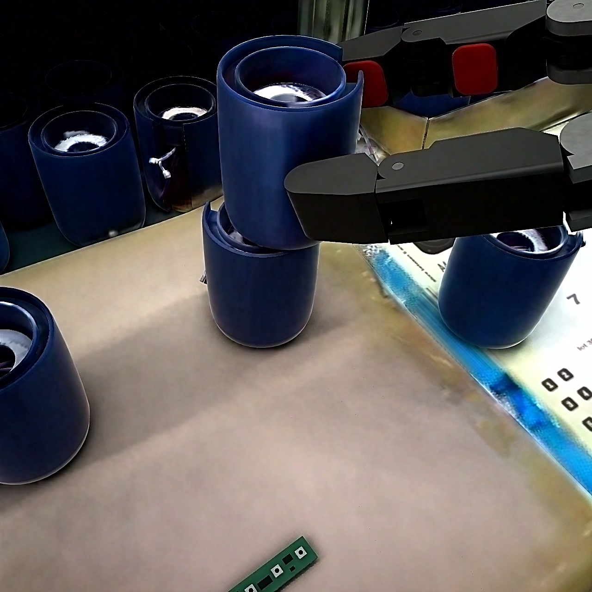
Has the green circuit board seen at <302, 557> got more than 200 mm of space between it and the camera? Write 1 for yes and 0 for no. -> 1
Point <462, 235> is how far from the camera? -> 319 mm.
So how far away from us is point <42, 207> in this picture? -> 602 mm.
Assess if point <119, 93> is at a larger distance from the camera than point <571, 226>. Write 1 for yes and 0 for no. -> 1
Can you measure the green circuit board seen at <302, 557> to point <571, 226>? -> 260 mm.
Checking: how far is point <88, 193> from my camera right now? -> 537 mm.
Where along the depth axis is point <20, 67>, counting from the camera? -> 609 mm.
